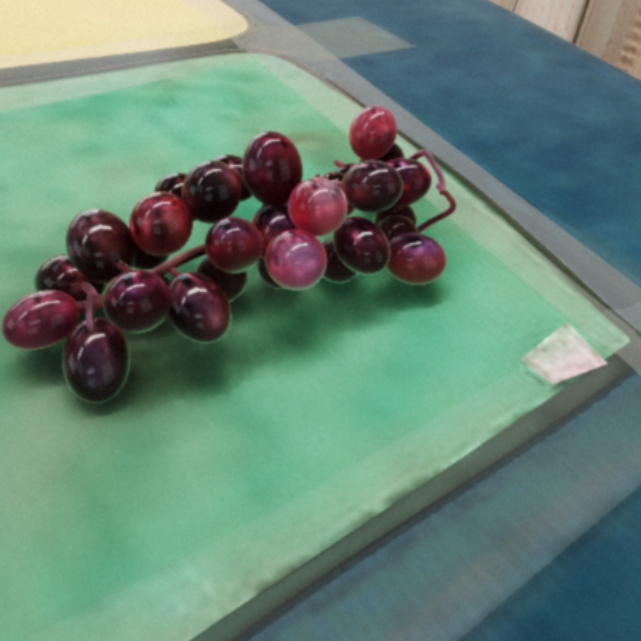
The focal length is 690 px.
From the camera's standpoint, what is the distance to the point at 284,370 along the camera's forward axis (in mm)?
224

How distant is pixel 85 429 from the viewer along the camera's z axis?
0.666ft

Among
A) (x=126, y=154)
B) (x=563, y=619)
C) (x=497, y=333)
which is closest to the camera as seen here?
(x=563, y=619)

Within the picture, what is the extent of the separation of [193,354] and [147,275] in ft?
0.123

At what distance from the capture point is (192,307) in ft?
0.660

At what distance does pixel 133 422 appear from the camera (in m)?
0.206

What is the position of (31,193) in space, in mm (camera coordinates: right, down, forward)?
(-111, -50, 277)

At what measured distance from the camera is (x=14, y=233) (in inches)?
10.18

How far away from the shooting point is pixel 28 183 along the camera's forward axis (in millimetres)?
282

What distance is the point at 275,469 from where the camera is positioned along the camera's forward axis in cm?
19.9

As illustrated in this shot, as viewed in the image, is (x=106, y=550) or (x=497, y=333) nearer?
(x=106, y=550)

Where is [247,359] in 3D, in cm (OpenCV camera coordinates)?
(-2.2, 1.2, 22.6)

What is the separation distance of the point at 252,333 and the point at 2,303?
0.078m

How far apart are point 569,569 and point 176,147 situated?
0.756 ft

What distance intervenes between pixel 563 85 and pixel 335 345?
289 mm

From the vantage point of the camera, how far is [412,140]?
0.333 meters

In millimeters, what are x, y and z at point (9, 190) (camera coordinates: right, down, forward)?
(-119, -51, 277)

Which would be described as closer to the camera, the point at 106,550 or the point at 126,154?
the point at 106,550

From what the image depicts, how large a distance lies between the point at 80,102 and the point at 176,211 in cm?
15.7

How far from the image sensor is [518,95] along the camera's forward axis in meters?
0.401

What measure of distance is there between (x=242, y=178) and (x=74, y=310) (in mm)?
67

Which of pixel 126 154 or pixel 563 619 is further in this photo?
pixel 126 154

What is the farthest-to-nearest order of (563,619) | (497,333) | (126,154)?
(126,154) → (497,333) → (563,619)
